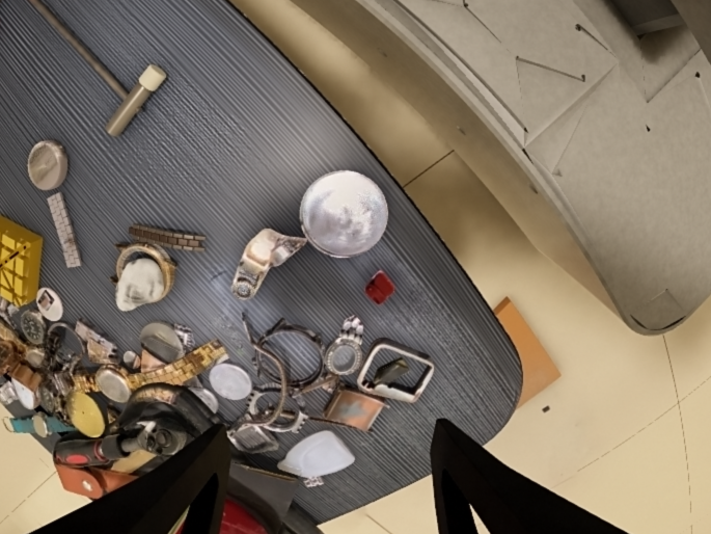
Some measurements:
Tell me the distance from the viewpoint to the large silver disc at (345, 225). (Unit: centimeters) Digits only.
20.9
What's the distance from my viewpoint to the surface at (653, 55)? (Unit: centimeters) Digits only.
18.8
Say the depth of the white faced watch at (25, 396). (Unit: centimeters) Digits only.
24.3
What's the camera depth reading for the gold metal watch at (203, 359)? (Unit: centimeters) Digits only.
23.9
